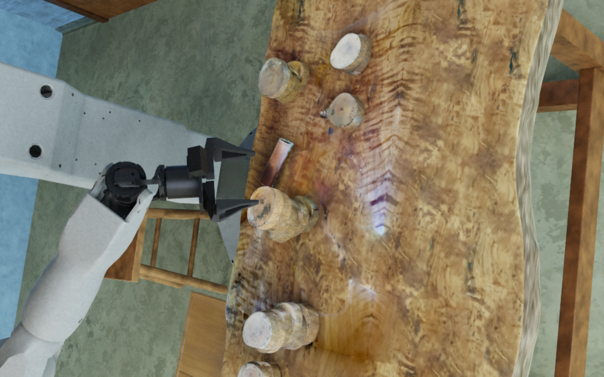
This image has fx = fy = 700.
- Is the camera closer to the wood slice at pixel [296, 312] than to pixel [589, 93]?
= yep
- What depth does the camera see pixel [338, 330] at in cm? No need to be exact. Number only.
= 127
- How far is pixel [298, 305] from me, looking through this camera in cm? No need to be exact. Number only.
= 132
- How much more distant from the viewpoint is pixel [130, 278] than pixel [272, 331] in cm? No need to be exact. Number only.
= 130
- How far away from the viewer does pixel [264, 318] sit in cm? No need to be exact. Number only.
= 123
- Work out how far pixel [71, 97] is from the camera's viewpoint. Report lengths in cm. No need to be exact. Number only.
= 144
